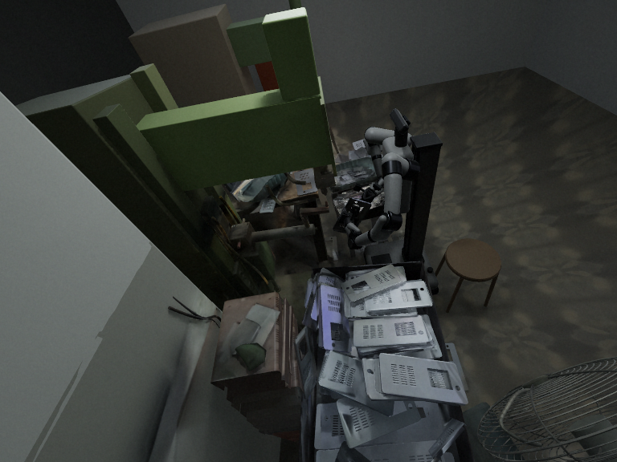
Which of these two is further from the camera: the surface at (x=402, y=138), the stool at (x=469, y=259)?
[1] the stool at (x=469, y=259)
[2] the surface at (x=402, y=138)
[1]
please estimate depth for the vented panel at (x=386, y=379)
[1] 45.8 cm
[2] 84.8 cm
[2]
What distance separates the grey wire floor fan at (x=590, y=427) from the camera?
[1] 296.2 cm
[2] 604.7 cm
[3] 71.1 cm
[4] 145.1 cm
[3]
